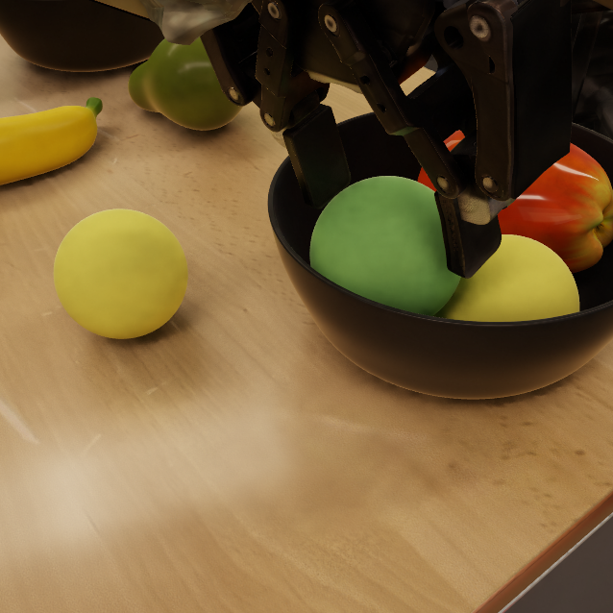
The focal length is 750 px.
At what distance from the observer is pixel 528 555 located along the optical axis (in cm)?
25.9

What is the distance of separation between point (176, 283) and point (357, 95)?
10.70 inches

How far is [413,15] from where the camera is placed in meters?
0.19

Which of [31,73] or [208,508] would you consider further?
[31,73]

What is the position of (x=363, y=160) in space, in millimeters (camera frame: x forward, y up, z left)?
(383, 74, -29)

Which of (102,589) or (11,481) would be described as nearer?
(102,589)

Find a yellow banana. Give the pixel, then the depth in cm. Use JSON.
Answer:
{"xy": [41, 145], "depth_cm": 45.5}

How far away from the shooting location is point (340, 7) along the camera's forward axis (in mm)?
204

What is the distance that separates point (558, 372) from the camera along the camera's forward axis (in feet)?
0.95

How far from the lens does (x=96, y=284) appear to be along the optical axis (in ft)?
1.03

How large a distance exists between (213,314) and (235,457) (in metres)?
0.09

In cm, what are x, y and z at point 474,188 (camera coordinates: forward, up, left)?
(22.4, 3.5, -5.0)

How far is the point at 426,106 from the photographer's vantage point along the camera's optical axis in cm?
21.6

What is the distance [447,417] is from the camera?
30.9 centimetres

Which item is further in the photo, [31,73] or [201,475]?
[31,73]

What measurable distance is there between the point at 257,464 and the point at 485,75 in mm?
174

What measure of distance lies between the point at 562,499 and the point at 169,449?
0.15 meters

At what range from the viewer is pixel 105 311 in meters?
0.32
